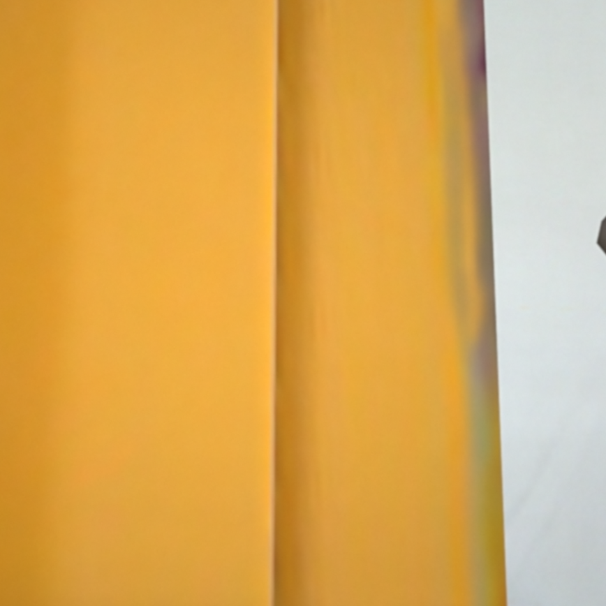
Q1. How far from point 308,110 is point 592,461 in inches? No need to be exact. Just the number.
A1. 7

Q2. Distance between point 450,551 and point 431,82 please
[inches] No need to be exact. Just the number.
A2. 2

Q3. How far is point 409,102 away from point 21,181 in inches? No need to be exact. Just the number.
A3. 2

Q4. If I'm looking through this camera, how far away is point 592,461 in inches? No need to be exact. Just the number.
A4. 10

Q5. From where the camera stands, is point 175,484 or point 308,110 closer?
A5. point 175,484

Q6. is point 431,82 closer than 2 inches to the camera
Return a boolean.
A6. false

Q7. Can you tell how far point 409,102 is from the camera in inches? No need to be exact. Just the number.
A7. 5

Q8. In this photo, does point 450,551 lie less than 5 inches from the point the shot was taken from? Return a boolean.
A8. true

